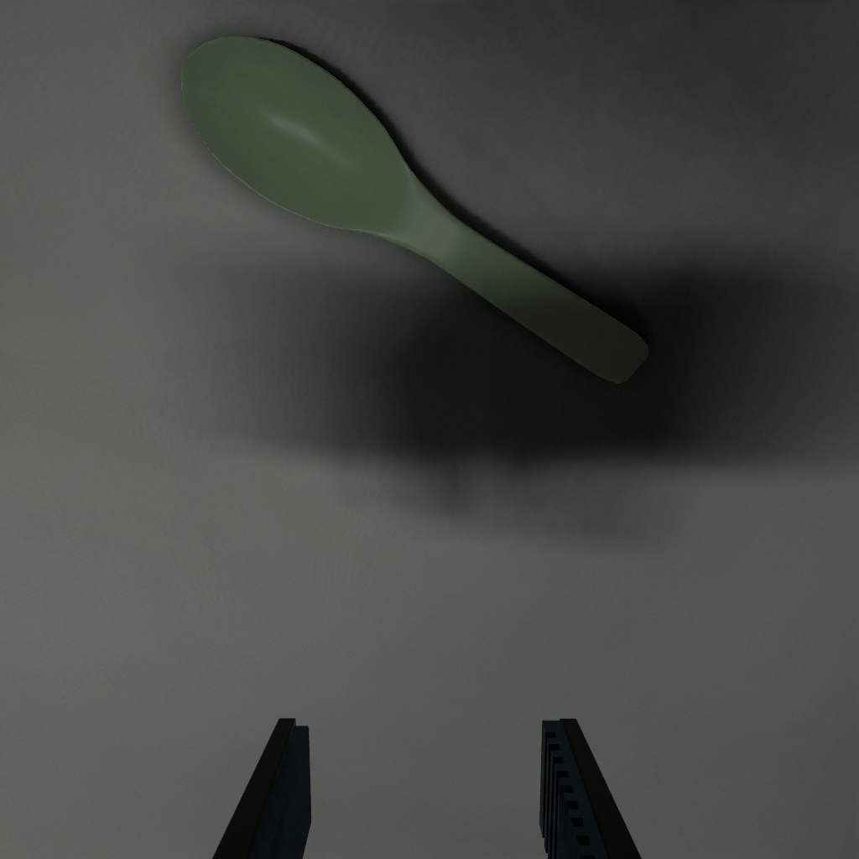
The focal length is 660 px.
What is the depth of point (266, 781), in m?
0.12
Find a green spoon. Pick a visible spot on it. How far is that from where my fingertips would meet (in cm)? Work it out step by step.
Where the fingertips would meet: at (427, 773), depth ≈ 14.0 cm
Green spoon: at (265, 97), depth ≈ 17.4 cm
Forward = object depth - fingertip depth = 17.4 - 14.0 = 3.4 cm
Right of the fingertips ≈ -4.3 cm
Down from the fingertips ≈ -16.0 cm
Total distance = √(forward² + right² + down²) = √(3.4² + (-4.3)² + (-16.0)²) = 16.9 cm
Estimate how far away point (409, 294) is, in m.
0.21
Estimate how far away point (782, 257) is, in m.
0.20
